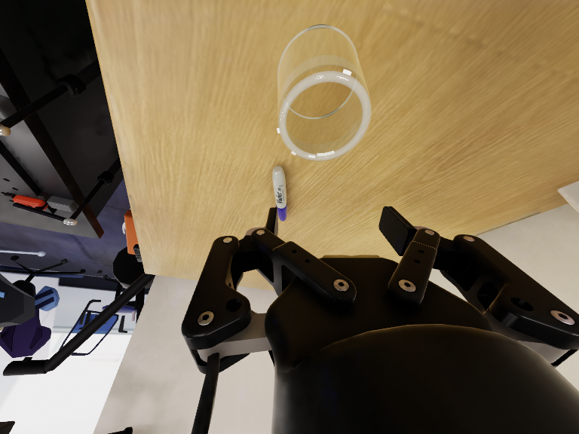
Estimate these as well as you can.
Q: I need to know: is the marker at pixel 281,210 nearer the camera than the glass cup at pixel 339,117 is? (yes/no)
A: No.
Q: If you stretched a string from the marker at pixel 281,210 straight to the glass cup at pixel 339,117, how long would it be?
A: They're about 22cm apart.
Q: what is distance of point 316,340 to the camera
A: That's 6cm.
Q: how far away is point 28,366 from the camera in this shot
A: Close to 83cm.
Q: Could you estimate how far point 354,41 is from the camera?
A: It's about 18cm away.
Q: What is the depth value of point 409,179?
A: Somewhere near 32cm.
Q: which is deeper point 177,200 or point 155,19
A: Point 177,200 is the farther one.
